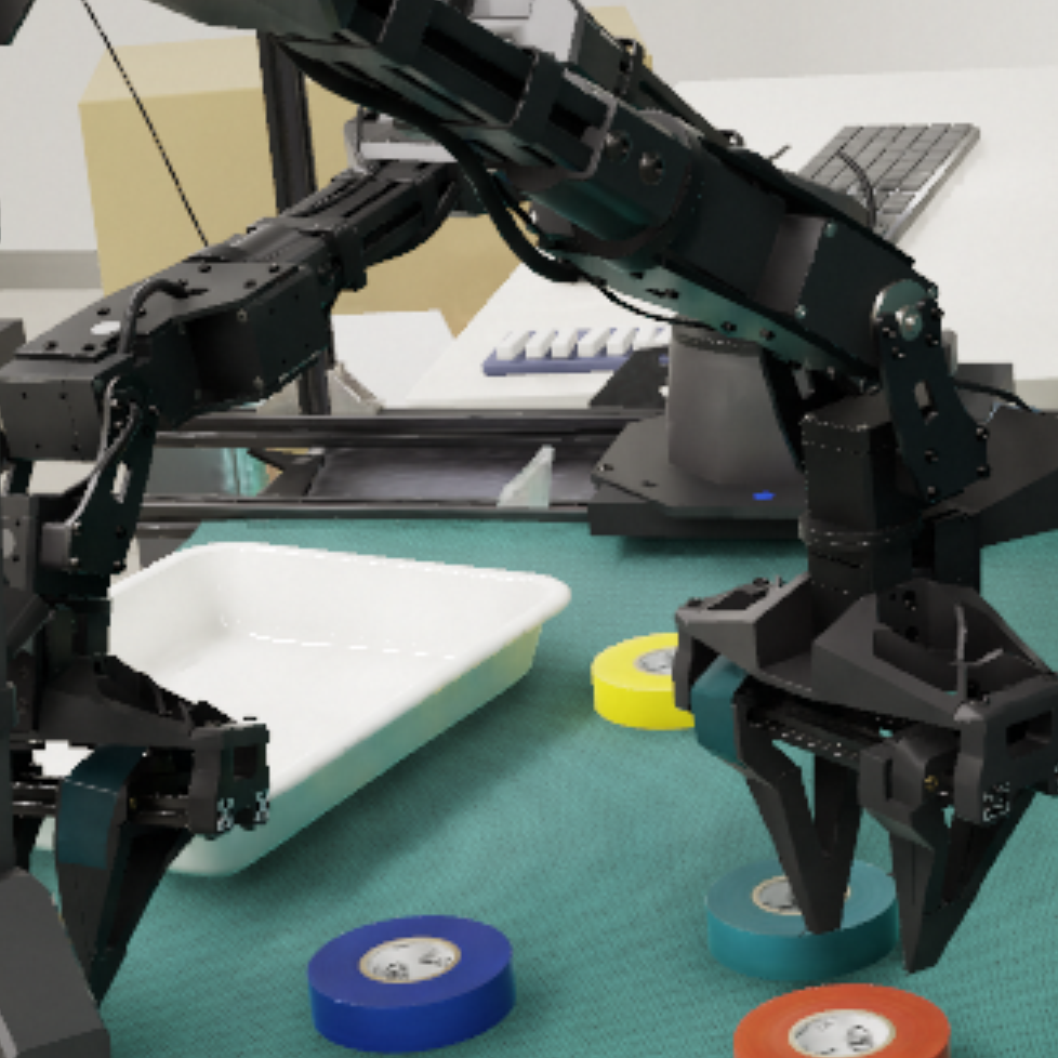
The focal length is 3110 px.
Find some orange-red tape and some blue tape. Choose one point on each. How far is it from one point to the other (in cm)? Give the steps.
Orange-red tape: pixel (877, 1040), depth ≈ 107.6 cm
Blue tape: pixel (446, 962), depth ≈ 115.1 cm
Difference across the image ≈ 15.8 cm
Depth difference = 115.1 - 107.6 = 7.5 cm
Distance = sqrt(difference across the image^2 + depth difference^2) = sqrt(15.8^2 + 7.5^2) = 17.5 cm
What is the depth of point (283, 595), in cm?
152.3
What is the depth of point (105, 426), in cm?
108.1
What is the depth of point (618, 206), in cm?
85.8
